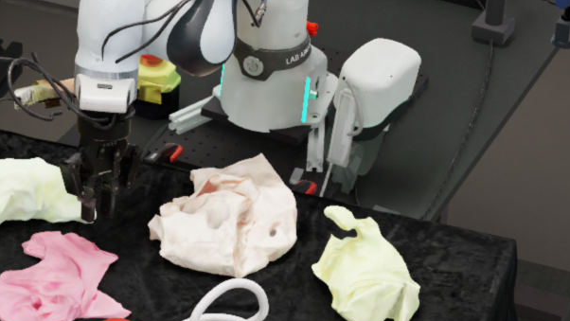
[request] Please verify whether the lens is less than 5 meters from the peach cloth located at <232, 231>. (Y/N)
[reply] Y
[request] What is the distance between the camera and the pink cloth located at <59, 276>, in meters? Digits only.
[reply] 3.16
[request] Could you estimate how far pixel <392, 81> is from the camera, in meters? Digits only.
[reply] 3.43
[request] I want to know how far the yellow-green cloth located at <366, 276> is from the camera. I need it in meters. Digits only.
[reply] 3.13
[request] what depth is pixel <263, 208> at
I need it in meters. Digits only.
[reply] 3.24
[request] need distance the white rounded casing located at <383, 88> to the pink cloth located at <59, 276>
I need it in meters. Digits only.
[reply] 0.59
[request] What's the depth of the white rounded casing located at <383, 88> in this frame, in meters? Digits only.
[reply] 3.42
